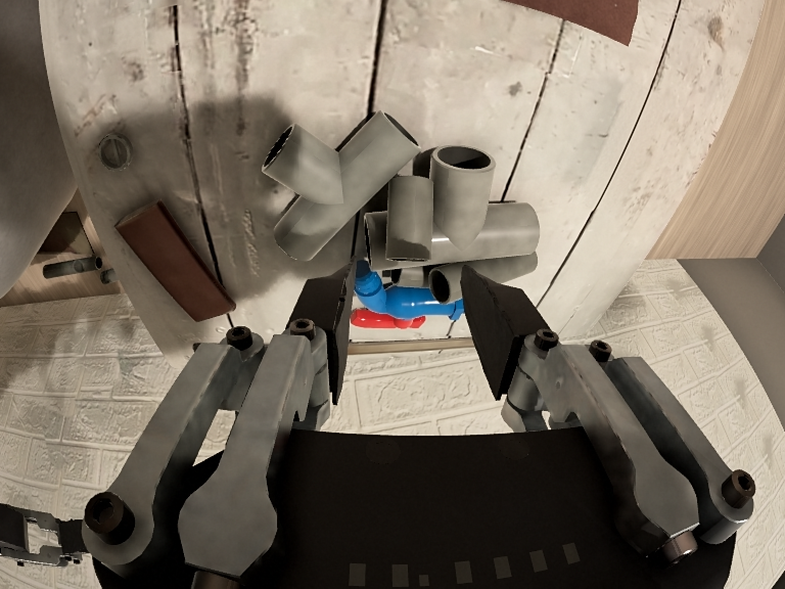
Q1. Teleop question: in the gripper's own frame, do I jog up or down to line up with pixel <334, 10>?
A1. up

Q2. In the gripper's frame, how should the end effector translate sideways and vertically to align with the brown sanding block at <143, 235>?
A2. 14.6 centimetres left; 1.0 centimetres up

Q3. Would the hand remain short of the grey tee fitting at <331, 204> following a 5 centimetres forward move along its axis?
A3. no

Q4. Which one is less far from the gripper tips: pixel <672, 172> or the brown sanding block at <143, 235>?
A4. the brown sanding block

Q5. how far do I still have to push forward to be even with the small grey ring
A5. 1.6 centimetres

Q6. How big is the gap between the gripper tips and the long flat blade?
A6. 16.0 centimetres

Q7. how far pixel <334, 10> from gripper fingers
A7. 11.5 centimetres

